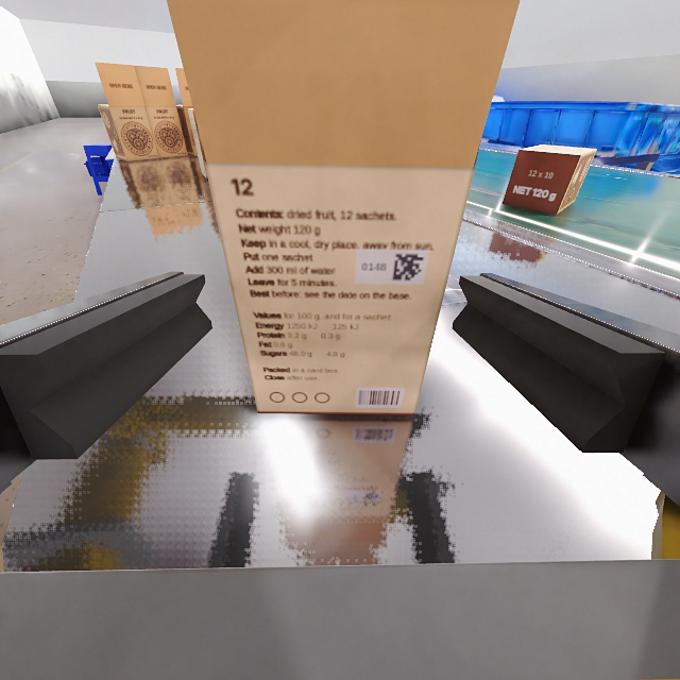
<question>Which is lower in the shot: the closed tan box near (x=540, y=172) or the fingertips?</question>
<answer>The fingertips</answer>
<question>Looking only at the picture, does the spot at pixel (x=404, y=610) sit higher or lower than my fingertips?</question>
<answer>Lower</answer>
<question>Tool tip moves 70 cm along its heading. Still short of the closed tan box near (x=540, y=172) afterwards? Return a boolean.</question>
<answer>False</answer>
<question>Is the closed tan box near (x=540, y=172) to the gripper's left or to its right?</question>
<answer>right</answer>
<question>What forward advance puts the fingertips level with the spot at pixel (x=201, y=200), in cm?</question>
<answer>38.0</answer>
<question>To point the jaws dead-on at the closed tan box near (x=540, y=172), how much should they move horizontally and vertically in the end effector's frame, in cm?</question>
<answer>right 27.7 / up 8.0</answer>
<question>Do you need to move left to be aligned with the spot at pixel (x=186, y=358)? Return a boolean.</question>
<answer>True</answer>
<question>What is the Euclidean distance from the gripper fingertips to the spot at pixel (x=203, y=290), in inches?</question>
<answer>6.0</answer>
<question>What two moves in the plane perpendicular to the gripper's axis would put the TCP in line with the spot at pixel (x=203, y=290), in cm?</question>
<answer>left 10.0 / down 2.5</answer>
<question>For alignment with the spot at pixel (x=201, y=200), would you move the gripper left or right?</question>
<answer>left</answer>
